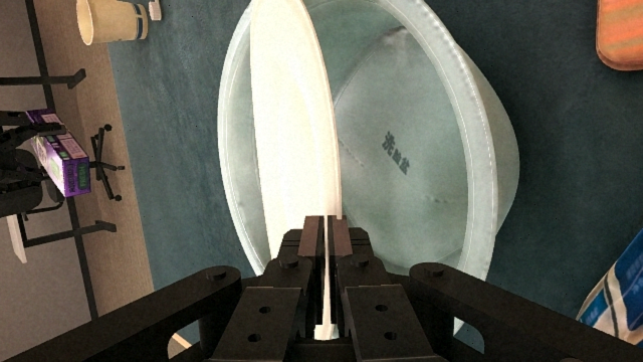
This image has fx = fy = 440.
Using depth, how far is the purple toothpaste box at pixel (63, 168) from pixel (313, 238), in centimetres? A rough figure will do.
I'd say 59 centimetres.
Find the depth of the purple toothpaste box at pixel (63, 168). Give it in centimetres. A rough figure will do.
The camera is 61 centimetres from the purple toothpaste box at pixel (63, 168).
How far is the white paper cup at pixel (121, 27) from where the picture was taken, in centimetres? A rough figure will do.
66 centimetres or so.
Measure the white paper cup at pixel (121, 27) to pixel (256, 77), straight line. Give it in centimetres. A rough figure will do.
Somewhere around 47 centimetres.
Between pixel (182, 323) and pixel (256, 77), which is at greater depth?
Pixel (256, 77) sits farther back.
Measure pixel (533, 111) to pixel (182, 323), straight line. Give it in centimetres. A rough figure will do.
roughly 24 centimetres
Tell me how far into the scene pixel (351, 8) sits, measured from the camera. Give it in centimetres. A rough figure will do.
Approximately 29 centimetres.
